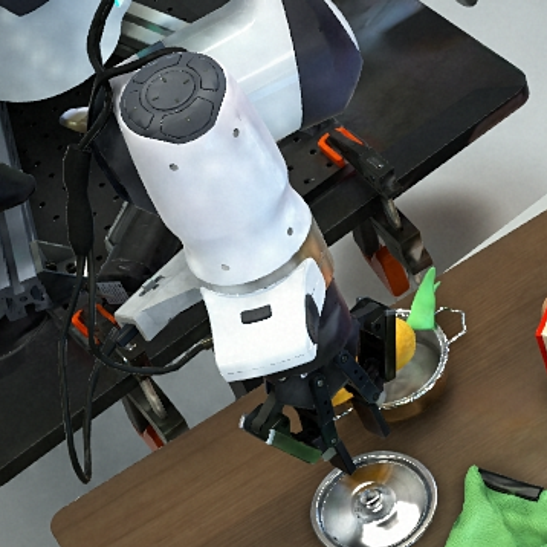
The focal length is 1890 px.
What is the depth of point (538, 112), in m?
2.705
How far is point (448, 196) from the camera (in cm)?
264.0
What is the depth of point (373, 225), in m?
1.693
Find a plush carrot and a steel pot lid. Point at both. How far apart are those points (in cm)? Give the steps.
Plush carrot: pixel (422, 309), depth ~ 150.4 cm
Steel pot lid: pixel (396, 503), depth ~ 143.8 cm
Difference in the image plane ~ 15.1 cm
Depth difference = 150.4 - 143.8 = 6.6 cm
Distance = sqrt(difference in the image plane**2 + depth difference**2) = sqrt(15.1**2 + 6.6**2) = 16.5 cm
